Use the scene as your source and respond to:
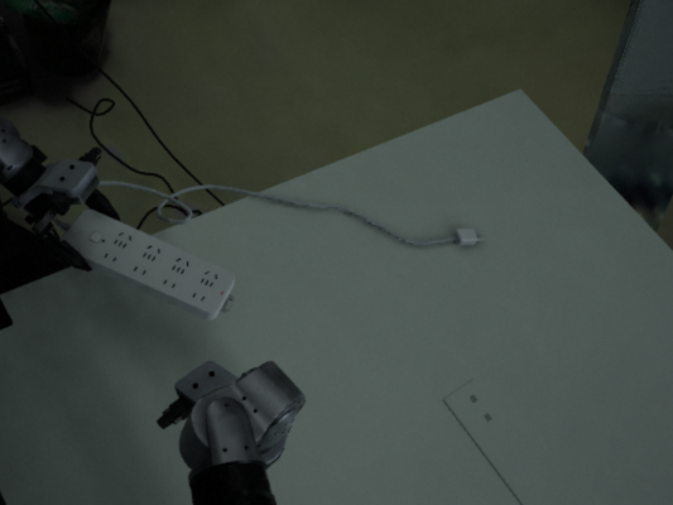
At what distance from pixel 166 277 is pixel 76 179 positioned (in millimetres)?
160

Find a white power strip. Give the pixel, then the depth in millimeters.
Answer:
[121,250], 848 millimeters

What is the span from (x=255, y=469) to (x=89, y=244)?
1.467 feet

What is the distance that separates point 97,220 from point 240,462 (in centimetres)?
46.6

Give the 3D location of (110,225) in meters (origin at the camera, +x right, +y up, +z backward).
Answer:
(-0.287, 0.034, -0.864)

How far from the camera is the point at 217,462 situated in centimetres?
50.3

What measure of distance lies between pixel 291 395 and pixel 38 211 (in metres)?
0.428

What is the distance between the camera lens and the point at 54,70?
1.972 meters

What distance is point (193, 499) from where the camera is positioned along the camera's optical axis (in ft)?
1.659

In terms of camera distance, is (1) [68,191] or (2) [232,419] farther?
(1) [68,191]

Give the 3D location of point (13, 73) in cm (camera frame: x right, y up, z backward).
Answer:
(-86.9, 48.0, -183.1)

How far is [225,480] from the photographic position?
495mm

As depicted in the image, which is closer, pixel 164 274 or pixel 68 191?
pixel 68 191

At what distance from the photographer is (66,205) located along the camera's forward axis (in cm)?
80.5

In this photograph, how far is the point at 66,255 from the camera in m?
0.818

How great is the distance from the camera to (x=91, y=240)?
2.771ft

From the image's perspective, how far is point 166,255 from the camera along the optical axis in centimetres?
85.9

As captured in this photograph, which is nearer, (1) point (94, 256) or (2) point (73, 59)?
(1) point (94, 256)
